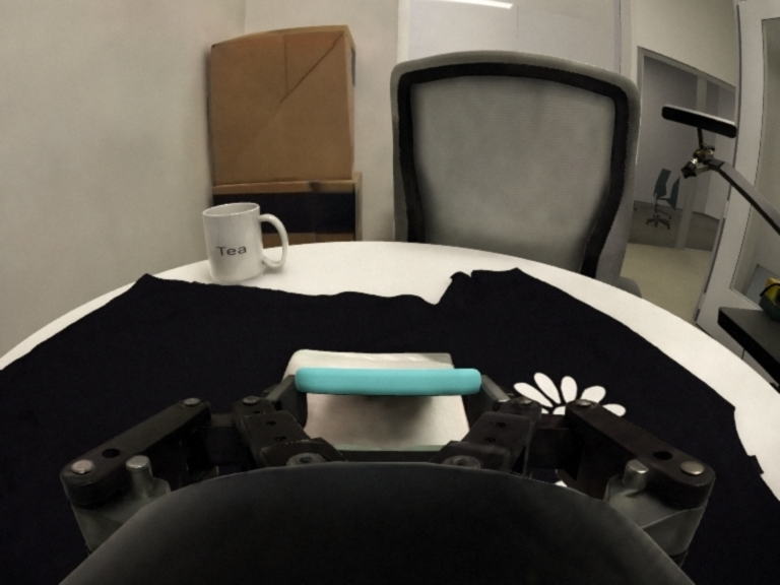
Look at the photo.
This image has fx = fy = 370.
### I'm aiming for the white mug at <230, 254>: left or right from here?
Left

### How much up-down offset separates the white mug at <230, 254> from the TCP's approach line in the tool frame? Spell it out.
Up seventy-nine millimetres

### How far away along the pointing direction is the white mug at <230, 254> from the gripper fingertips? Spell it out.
Three hundred ten millimetres

